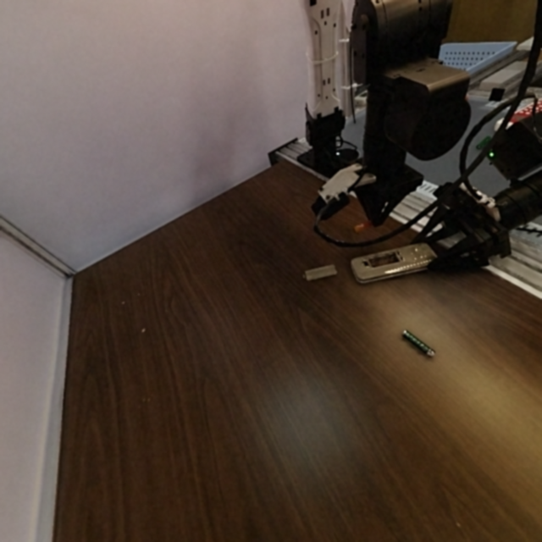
Distance from pixel (434, 502) to the remote control battery cover at (309, 275)?
Answer: The distance from the remote control battery cover at (309, 275) to pixel (434, 502) is 324 mm.
Tell me if the beige remote control at (369, 267) is beyond 700 mm from the camera. Yes or no?
Answer: no
In terms of distance to the camera, which is greater: pixel (490, 539) or the remote control battery cover at (309, 275)?
Answer: Between pixel (490, 539) and the remote control battery cover at (309, 275), the greater distance from the camera belongs to the remote control battery cover at (309, 275).
